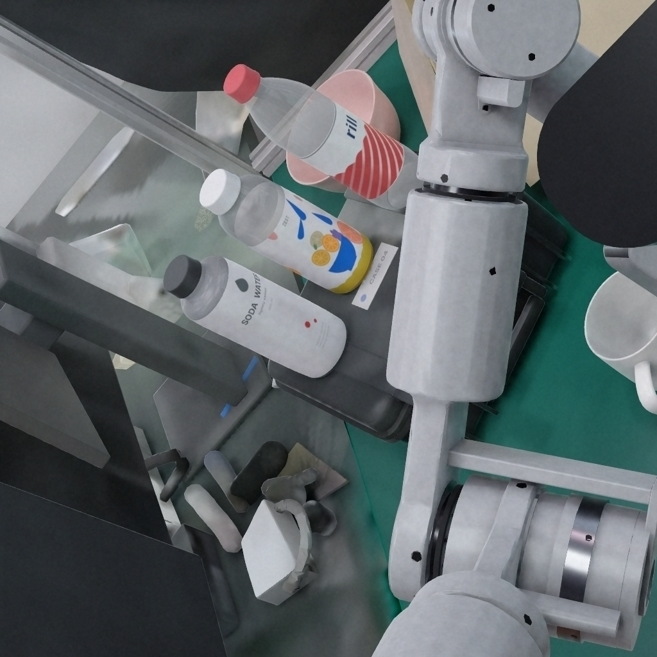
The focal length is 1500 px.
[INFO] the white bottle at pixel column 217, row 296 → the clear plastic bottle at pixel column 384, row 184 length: 0.2 m
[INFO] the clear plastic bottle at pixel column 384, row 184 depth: 1.4 m
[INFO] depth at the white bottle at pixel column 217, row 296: 1.3 m
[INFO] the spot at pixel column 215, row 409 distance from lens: 1.8 m
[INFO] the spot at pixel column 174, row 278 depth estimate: 1.3 m
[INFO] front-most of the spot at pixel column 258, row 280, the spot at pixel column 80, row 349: The spot at pixel column 258, row 280
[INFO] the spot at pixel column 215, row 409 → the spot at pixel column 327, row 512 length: 0.3 m
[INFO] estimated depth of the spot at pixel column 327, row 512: 1.5 m
